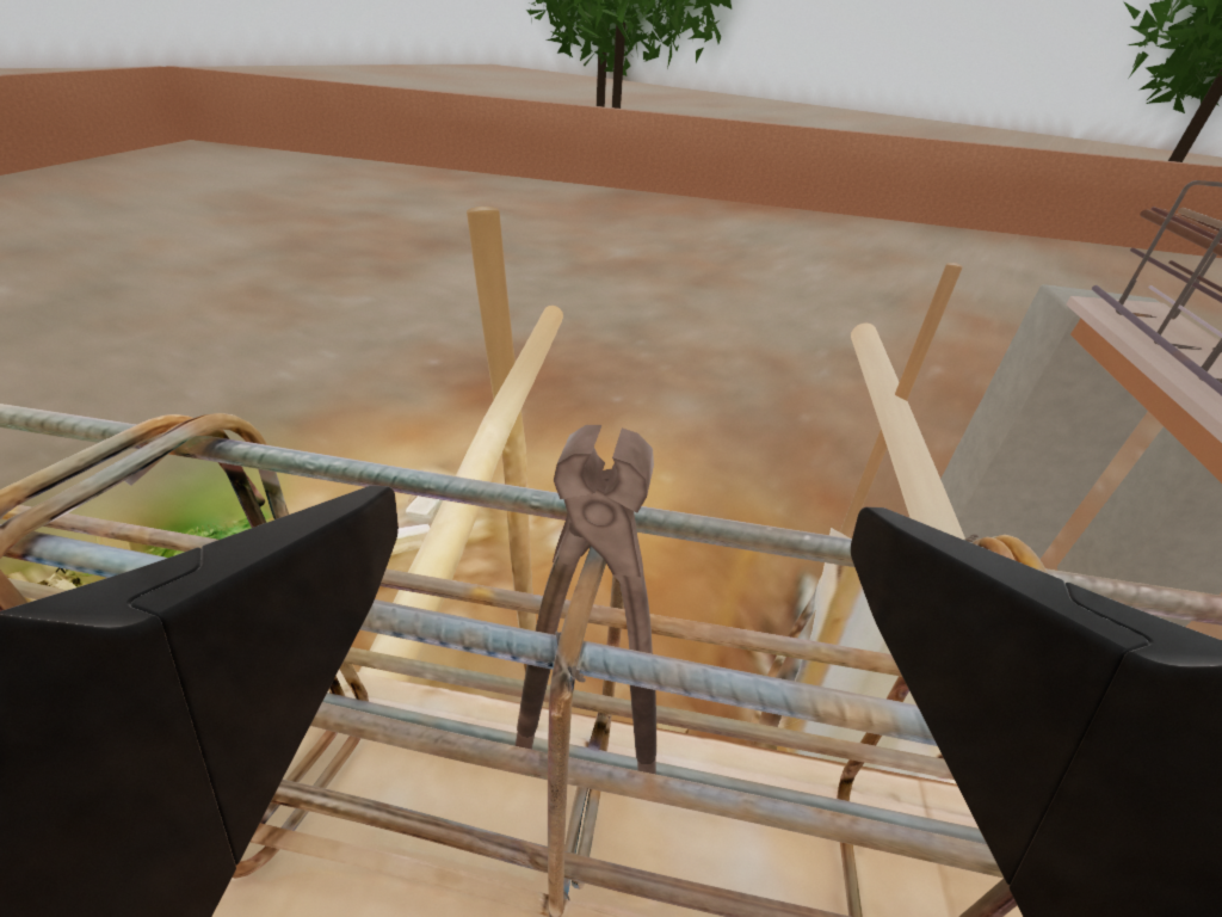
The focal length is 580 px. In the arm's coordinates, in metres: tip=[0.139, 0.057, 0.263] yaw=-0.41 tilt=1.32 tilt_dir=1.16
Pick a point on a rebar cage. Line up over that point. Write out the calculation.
Rebar cage: pixel (355, 721)
Where the gripper would land: below the picture
Gap right in the picture ≈ -0.101 m
Gap up in the picture ≈ 0.048 m
Picture right, in the arm's axes = (cos(yaw), sin(yaw)) = (cos(-0.41), sin(-0.41)) = (0.917, -0.399)
Picture up, in the arm's axes = (-sin(yaw), cos(yaw)) = (0.399, 0.917)
Move = gap right × picture right + gap up × picture up = -0.101 × (0.917, -0.399) + 0.048 × (0.399, 0.917) = (-0.073, 0.084) m
New position = tip + move = (0.139, 0.057) + (-0.073, 0.084) = (0.066, 0.141) m
Length of the move = √((-0.073)² + 0.084²) = 0.111 m
Lined up to begin with (within 0.02 m)? 0.111 ≥ 0.02, so no
